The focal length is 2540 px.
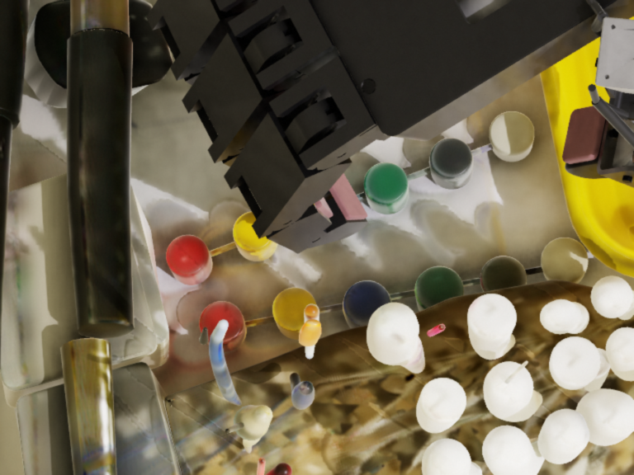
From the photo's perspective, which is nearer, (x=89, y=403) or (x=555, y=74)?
(x=89, y=403)

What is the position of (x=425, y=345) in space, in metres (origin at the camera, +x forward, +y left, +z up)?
(1.021, -0.044, -0.043)

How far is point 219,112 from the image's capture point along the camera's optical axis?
0.952 metres

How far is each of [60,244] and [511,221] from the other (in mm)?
196

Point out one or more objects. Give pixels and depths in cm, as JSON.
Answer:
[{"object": "paint pot strip", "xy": [455, 163], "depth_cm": 107.0}, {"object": "white float", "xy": [569, 320], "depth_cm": 95.7}]

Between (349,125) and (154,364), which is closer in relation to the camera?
(349,125)

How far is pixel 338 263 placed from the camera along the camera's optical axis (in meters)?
1.081

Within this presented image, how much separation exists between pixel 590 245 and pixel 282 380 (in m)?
0.136

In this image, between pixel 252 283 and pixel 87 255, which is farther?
pixel 252 283

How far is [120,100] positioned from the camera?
39.93 inches

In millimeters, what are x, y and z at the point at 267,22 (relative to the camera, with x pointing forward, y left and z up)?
(912, 18, 77)

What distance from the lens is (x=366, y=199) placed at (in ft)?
3.552

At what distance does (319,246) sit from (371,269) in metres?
0.025

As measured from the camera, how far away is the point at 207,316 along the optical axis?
1.061m

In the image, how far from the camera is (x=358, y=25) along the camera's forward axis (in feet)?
2.933

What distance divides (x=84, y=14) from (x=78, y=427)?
0.557 feet

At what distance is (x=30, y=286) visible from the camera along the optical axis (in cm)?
101.4

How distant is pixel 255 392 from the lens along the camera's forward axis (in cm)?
102.2
